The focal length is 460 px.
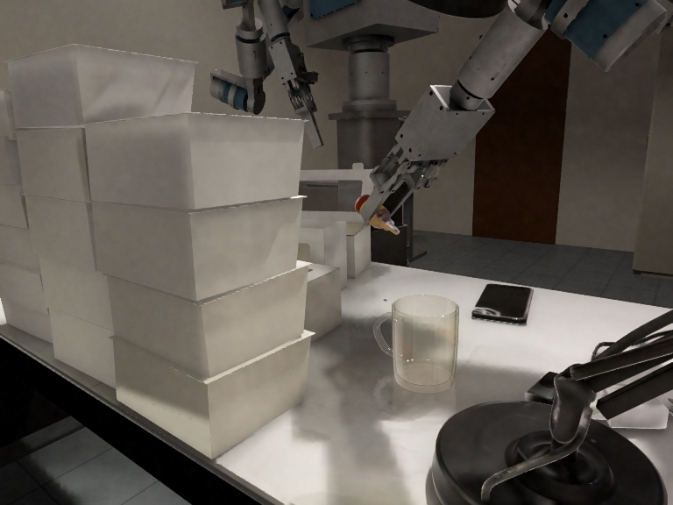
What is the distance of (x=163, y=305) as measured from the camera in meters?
0.405

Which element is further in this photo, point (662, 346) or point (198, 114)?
point (198, 114)

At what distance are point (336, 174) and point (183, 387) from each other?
69.6 cm

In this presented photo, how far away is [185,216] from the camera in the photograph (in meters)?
0.354

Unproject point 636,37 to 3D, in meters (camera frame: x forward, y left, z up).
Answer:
(0.373, -0.243, 0.174)

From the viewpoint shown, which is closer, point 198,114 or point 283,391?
point 198,114

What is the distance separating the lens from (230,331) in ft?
1.298

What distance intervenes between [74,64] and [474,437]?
1.558 feet

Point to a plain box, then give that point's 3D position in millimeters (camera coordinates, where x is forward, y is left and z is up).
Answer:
(198,173), at (345, 103, 59)

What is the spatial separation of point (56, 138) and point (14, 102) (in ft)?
0.339

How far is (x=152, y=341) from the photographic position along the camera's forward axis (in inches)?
16.93

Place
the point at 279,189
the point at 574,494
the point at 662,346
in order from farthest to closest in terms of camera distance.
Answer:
1. the point at 279,189
2. the point at 574,494
3. the point at 662,346

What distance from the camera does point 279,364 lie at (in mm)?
444

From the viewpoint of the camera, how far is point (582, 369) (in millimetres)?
283

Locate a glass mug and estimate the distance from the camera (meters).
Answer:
(421,372), 0.476 meters

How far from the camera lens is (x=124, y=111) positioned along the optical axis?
0.459 metres

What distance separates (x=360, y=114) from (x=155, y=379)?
767mm

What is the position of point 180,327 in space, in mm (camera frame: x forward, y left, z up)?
(394, 133, -64)

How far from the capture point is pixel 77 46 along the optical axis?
1.370 feet
